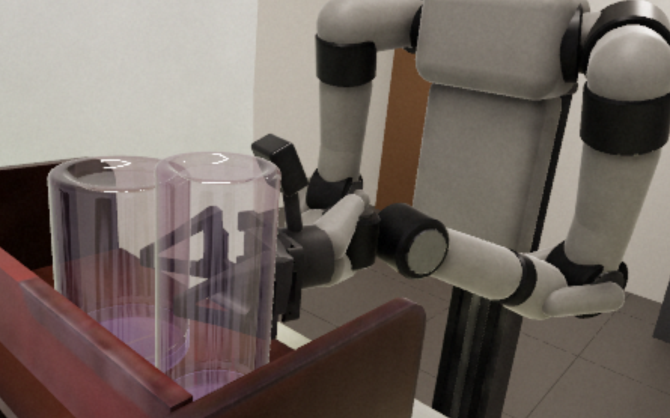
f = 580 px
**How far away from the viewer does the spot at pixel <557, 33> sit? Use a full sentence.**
The spot at pixel <557, 33> has a depth from the camera of 66.0 cm.

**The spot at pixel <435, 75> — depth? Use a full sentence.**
Measured from the camera, the spot at pixel <435, 75> is 76.5 cm away.

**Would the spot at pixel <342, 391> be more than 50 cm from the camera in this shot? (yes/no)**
no

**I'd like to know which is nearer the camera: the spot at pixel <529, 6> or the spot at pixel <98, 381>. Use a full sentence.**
The spot at pixel <529, 6> and the spot at pixel <98, 381> differ in depth, and the closer of them is the spot at pixel <98, 381>.

